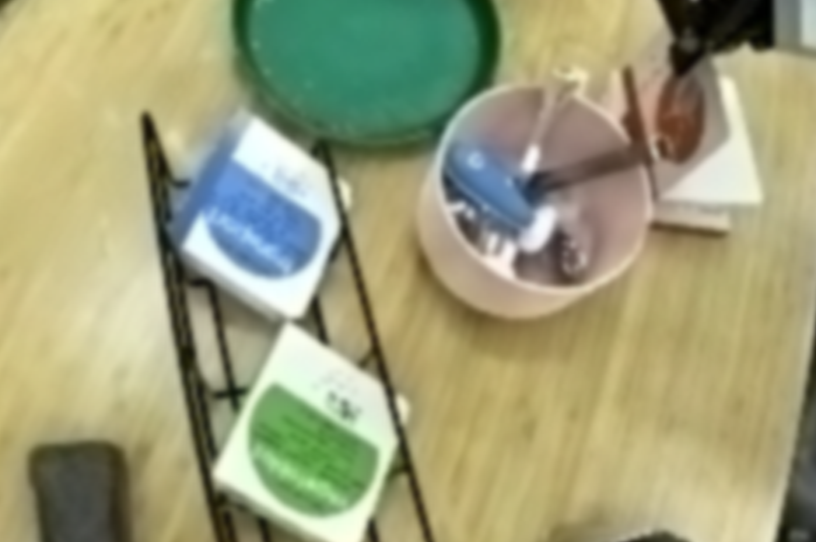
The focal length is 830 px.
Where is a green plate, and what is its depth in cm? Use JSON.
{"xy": [341, 26], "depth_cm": 56.4}
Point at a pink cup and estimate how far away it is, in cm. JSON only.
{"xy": [492, 124], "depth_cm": 51.0}
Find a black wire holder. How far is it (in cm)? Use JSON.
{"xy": [408, 466], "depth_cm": 41.7}
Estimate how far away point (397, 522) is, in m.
0.456
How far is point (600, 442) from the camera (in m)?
0.498
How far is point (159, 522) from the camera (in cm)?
42.8
